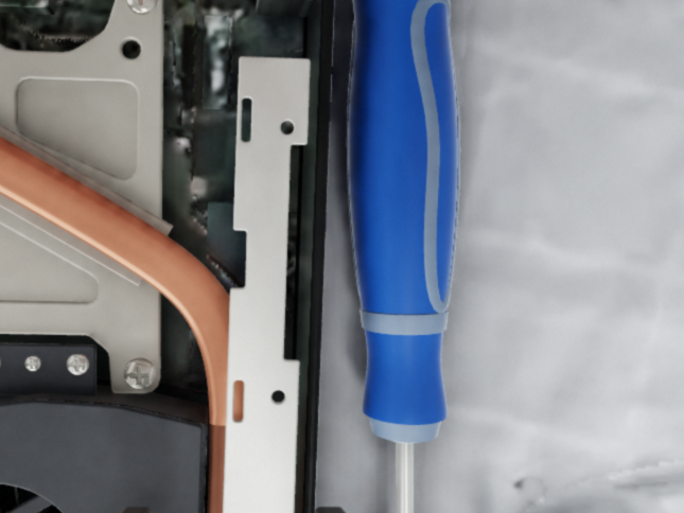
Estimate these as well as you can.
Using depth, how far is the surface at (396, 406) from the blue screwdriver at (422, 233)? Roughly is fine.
about 3 cm
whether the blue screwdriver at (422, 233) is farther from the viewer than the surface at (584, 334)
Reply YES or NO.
NO
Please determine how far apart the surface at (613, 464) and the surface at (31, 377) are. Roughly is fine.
about 13 cm
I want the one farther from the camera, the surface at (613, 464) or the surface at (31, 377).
the surface at (613, 464)
